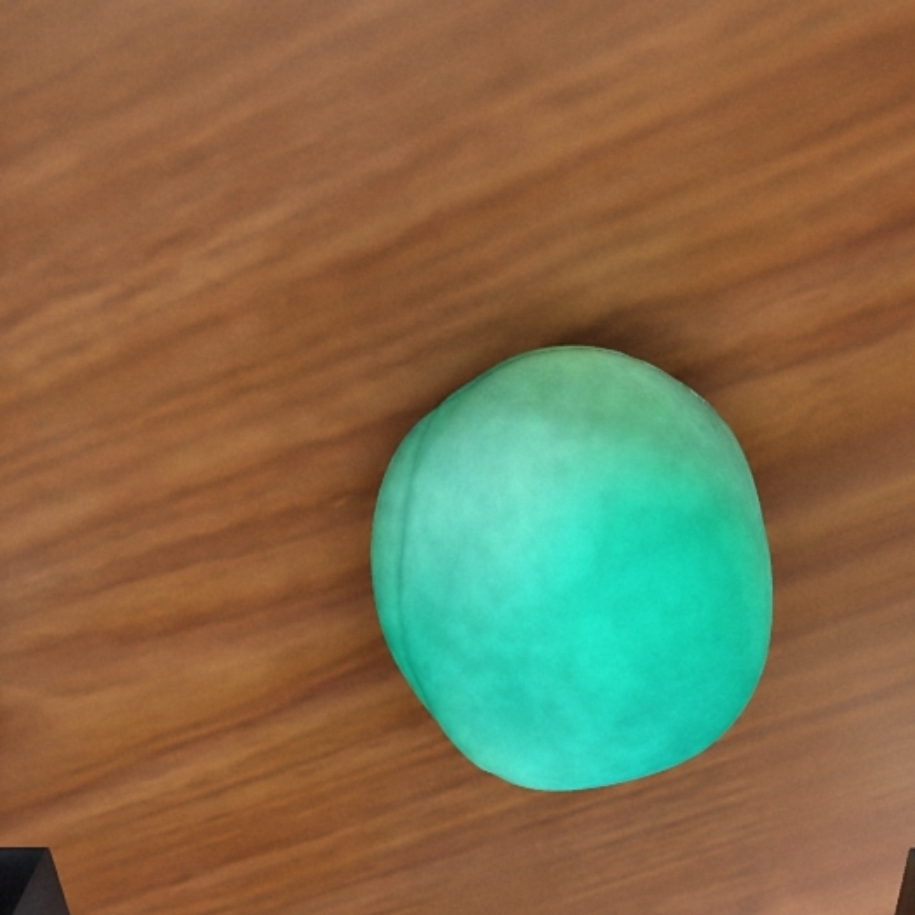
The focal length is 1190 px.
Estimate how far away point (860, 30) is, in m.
0.176
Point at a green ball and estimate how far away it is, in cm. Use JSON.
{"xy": [590, 493], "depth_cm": 15.6}
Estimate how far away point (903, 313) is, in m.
0.198
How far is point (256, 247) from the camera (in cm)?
19.4
